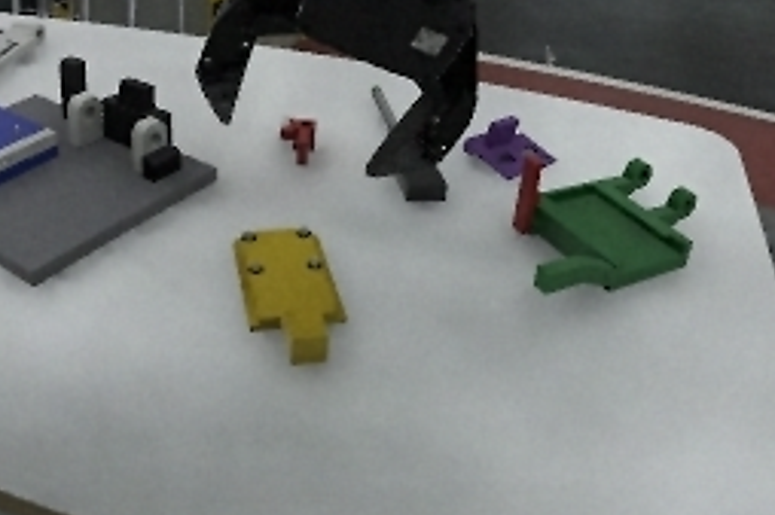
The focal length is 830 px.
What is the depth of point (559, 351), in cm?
47.5
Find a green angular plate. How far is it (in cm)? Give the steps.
Pixel: (599, 251)
Opposite edges: (513, 224), (674, 229)
Size in the image = √((674 - 513)² + (229 - 224)²) = 161 px
True size ≈ 11.3 cm
Depth = focal length × true size / size in the image = 830 × 11.3 / 161 = 58.3 cm
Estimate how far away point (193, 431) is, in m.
0.38
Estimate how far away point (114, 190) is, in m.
0.53
